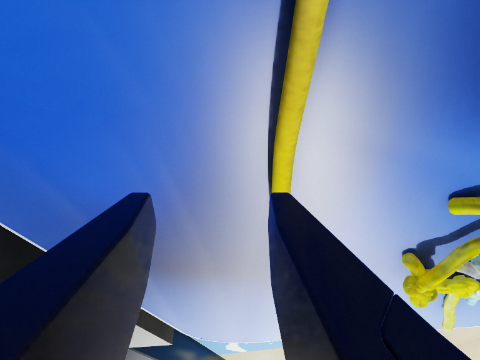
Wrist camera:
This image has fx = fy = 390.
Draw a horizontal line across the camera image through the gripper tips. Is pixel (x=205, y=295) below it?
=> Yes.
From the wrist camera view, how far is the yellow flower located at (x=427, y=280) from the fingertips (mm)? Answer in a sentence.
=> That's about 185 millimeters.
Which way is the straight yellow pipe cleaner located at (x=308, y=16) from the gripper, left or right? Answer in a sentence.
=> For the straight yellow pipe cleaner located at (x=308, y=16), it's right.
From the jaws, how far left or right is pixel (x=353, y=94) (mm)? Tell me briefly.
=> 44 millimeters to the right.
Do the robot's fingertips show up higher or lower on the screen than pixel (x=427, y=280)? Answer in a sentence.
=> In the camera image, the robot's fingertips appear higher than pixel (x=427, y=280).
